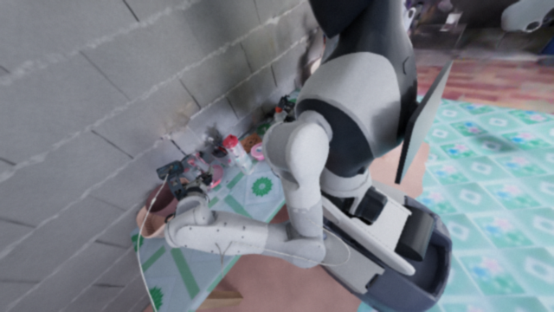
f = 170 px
From the camera, how far is the red-lidded container at pixel (245, 159)?
Options: 57.2 cm | 36.8 cm | 88.7 cm
88.7 cm
Does point (202, 222) fall at a range of less than 20 cm from the camera?
Options: No | Yes
No
Which one's further back, point (400, 200) or point (397, 95)?
Options: point (397, 95) | point (400, 200)
point (400, 200)
What's the camera depth reading for point (296, 208)?
Options: 63.9 cm | 24.4 cm | 39.5 cm | 103.4 cm
39.5 cm
What's the z-distance of point (346, 93) from the camera?
Options: 32.6 cm | 22.1 cm
32.6 cm
the camera and point (389, 239) more than 30 cm apart?
Options: Yes | No
Yes
